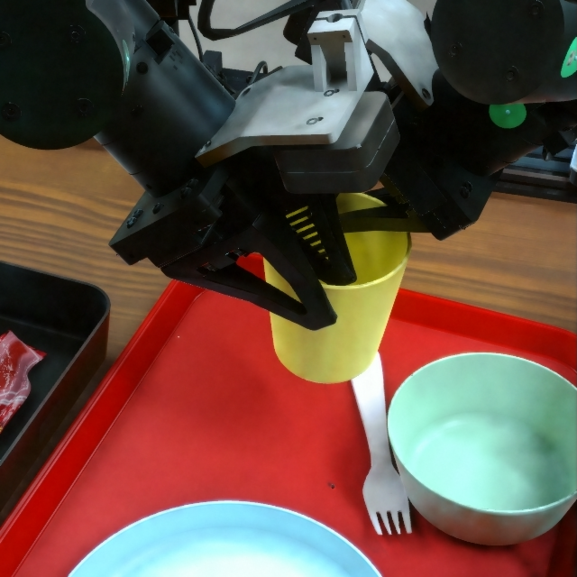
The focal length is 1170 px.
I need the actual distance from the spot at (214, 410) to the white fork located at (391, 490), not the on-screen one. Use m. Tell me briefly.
About 0.124 m, straight-line.
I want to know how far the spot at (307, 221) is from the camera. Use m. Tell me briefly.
0.558 m.
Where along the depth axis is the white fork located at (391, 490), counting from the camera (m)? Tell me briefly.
0.677 m or so.
